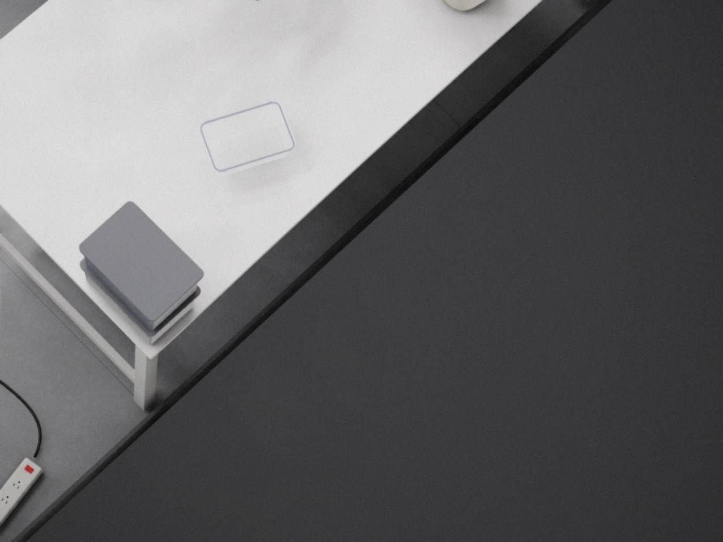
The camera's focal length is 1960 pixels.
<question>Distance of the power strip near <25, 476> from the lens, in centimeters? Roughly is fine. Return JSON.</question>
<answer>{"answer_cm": 509}</answer>
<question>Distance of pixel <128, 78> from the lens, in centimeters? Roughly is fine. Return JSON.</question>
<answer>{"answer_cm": 468}</answer>
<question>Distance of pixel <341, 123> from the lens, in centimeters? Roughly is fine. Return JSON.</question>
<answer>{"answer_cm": 471}</answer>
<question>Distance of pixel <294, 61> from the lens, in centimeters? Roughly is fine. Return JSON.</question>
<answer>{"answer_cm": 474}</answer>
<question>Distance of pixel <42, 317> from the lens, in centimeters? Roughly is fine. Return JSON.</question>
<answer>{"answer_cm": 525}</answer>
